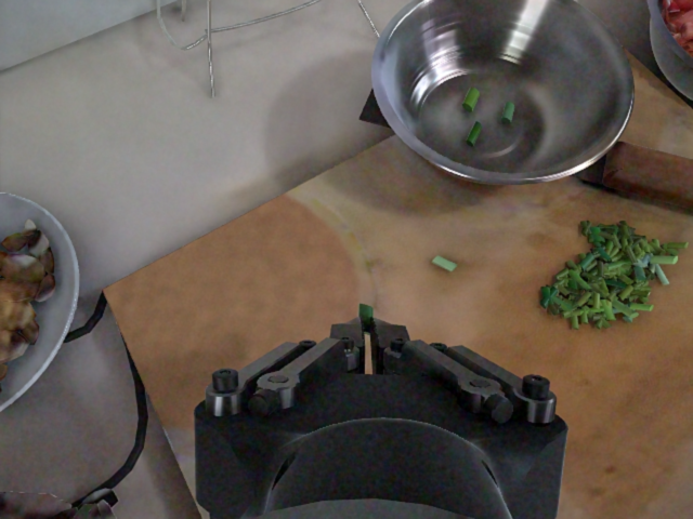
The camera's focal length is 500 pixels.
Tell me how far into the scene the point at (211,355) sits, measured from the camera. about 31 cm
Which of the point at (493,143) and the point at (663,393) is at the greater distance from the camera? the point at (493,143)
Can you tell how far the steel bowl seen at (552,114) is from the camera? about 36 cm
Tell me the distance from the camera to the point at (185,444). about 29 cm
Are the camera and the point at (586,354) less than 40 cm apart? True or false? true
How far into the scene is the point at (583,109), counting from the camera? about 34 cm
